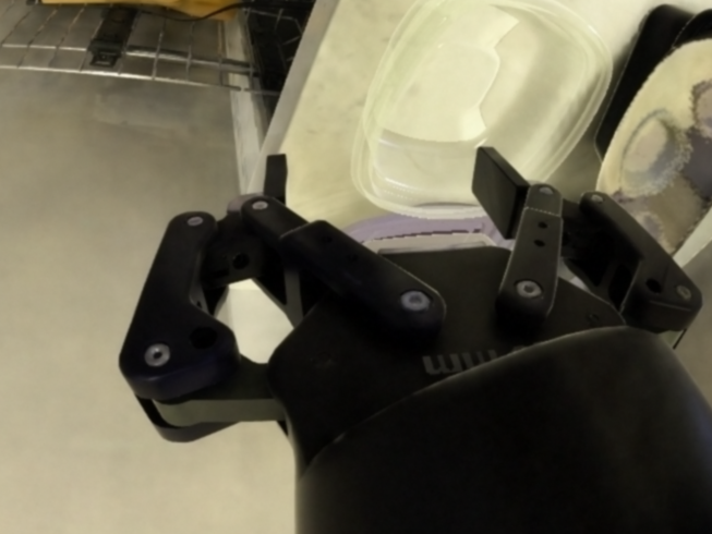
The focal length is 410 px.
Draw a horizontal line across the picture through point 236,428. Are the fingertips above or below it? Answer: Above
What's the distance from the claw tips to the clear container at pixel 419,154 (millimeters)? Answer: 152 millimeters
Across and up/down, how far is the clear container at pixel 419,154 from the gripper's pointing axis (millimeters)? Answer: Right 62 millimeters, down 52 millimeters
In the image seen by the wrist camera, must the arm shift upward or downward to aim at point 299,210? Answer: Down
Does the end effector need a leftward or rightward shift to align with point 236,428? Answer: Left
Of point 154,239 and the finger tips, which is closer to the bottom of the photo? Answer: Point 154,239
